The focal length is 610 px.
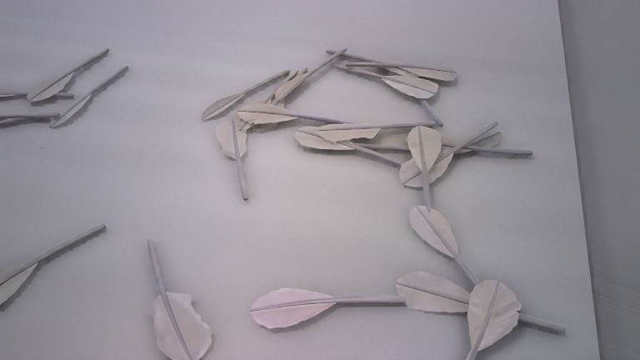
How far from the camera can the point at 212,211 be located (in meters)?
0.310

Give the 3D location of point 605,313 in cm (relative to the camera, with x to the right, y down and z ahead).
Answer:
(12.6, 5.9, 26.9)

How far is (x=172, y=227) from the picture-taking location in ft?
0.992

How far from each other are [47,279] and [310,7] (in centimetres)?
29.1

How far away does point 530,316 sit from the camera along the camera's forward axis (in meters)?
0.263

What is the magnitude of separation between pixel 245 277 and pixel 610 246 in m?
0.178

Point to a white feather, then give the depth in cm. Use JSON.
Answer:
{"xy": [278, 307], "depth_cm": 26.5}

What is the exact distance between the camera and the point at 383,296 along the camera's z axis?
0.267m

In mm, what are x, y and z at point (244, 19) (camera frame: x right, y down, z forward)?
(-57, -121, 459)

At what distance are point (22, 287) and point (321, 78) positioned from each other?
21.7cm

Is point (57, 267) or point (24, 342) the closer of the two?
point (24, 342)

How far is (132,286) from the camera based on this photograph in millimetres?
275

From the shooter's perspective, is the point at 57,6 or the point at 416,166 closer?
the point at 416,166

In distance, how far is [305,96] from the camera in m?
0.385

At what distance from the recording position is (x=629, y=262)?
0.290 meters

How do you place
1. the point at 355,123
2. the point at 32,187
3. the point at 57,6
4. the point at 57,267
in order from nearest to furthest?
the point at 57,267 → the point at 32,187 → the point at 355,123 → the point at 57,6

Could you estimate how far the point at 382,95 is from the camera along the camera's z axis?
15.19 inches

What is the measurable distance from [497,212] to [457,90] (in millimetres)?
109
